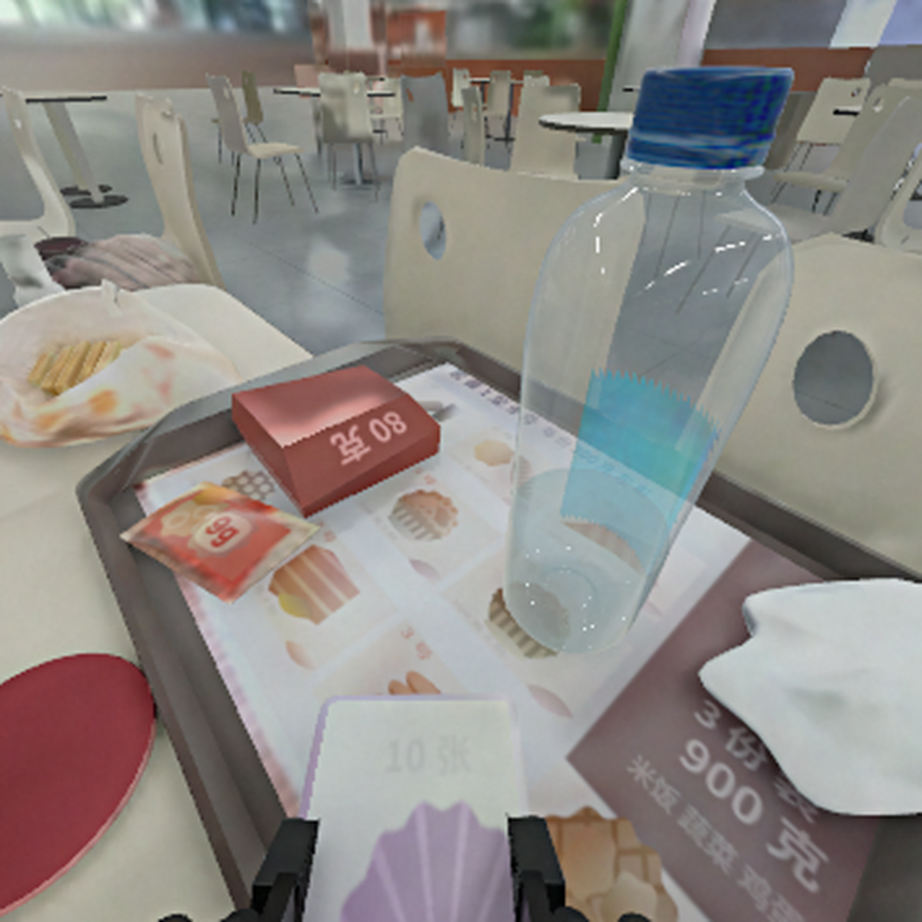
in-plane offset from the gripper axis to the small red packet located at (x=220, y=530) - 11.5 centimeters left and 4.7 centimeters up
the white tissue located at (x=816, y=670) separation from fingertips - 16.7 centimeters
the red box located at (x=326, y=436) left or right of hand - Left
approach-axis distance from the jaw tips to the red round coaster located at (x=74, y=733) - 8.3 centimeters
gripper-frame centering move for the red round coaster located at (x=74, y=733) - 14.2 centimeters left and 2.4 centimeters down
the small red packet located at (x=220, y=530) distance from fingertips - 19.5 centimeters
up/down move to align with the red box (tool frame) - 9.9 centimeters up
